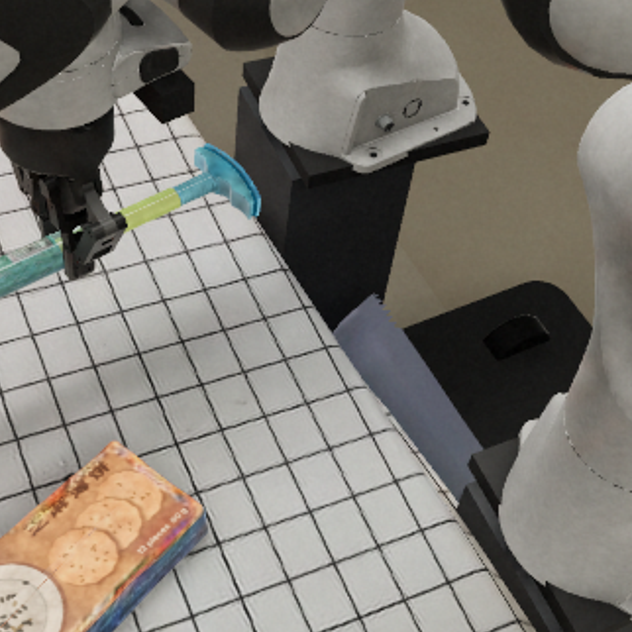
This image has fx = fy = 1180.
What's the spatial distance between the spot at (332, 28) and the spot at (466, 344)?
(a) 17.7 cm
(b) 78.6 cm
(c) 37.3 cm
(d) 8.4 cm
Answer: (b)
Find the distance between the spot at (424, 24) and the camera.
(a) 235.8 cm
(b) 472.0 cm
(c) 944.9 cm
(d) 117.8 cm
Answer: (d)
The spot at (332, 28) is how far from the camera?
(a) 105.5 cm
(b) 237.5 cm
(c) 158.3 cm
(d) 356.3 cm
Answer: (a)
How far back is the spot at (281, 244) relative to the spot at (605, 222), as seen by the camera?
(a) 53.7 cm
(b) 34.7 cm
Answer: (a)
